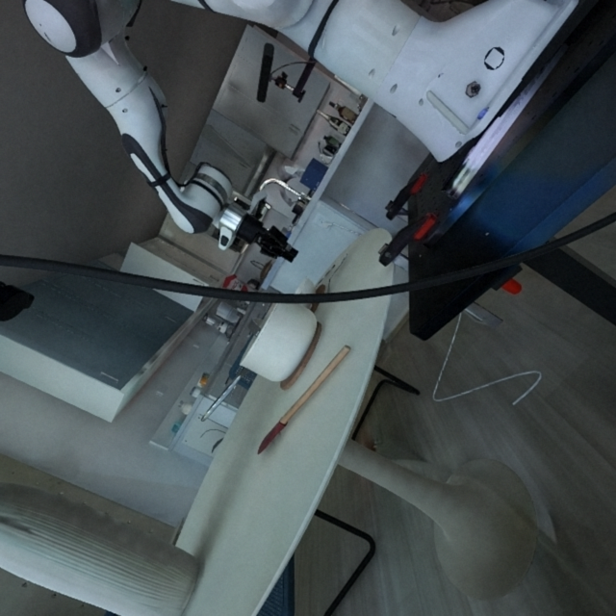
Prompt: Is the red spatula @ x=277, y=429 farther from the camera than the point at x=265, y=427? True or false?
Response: false

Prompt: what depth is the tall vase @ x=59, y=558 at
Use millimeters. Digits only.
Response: 540

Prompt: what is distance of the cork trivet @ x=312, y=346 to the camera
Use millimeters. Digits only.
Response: 753

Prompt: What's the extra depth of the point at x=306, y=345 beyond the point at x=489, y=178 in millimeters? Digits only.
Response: 333

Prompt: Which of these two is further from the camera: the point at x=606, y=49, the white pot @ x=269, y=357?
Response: white pot @ x=269, y=357

